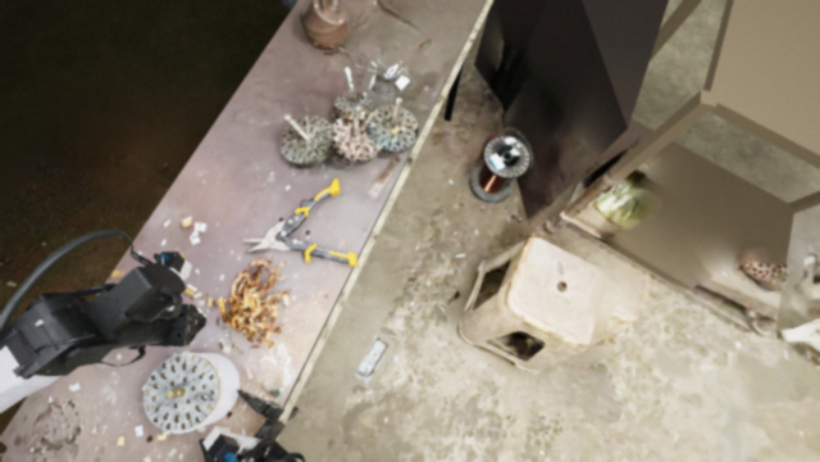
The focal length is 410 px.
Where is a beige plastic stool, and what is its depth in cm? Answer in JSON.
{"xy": [551, 299], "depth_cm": 115.2}
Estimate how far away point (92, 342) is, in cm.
48.1
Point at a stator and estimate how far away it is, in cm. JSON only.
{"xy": [311, 128], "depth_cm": 93.2}
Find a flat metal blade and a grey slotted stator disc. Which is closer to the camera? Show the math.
Flat metal blade: pixel (379, 186), depth ≈ 93.4 cm
Grey slotted stator disc: pixel (169, 406), depth ≈ 69.9 cm
Comparison: 69.9 < 93.4
Answer: grey slotted stator disc
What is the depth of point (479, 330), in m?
1.355
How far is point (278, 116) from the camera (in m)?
0.983
